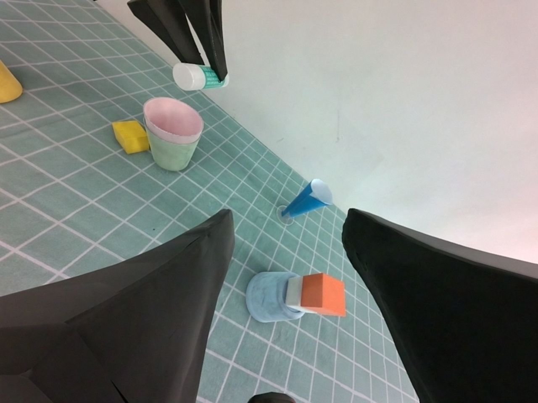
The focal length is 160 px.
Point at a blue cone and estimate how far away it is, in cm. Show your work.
Location: (320, 195)
Endpoints: (276, 214), (329, 188)
Size in pixels = √((329 − 276)² + (214 − 188)²) = 59 px
Real size ≈ 13.2 cm
Distance = focal length × real size ÷ size in pixels = 160 × 13.2 ÷ 59 = 35.8 cm
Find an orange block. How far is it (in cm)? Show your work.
Location: (329, 292)
Endpoints: (301, 291), (344, 295)
Size in pixels = √((344 − 301)² + (295 − 291)²) = 43 px
Real size ≈ 4.8 cm
Distance = focal length × real size ÷ size in pixels = 160 × 4.8 ÷ 43 = 17.9 cm
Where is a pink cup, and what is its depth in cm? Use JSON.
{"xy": [162, 111], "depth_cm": 25.6}
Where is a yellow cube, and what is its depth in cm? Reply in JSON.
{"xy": [133, 139], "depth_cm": 26.1}
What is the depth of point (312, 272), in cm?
36.1
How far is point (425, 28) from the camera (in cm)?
24.8
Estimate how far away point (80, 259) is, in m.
0.196
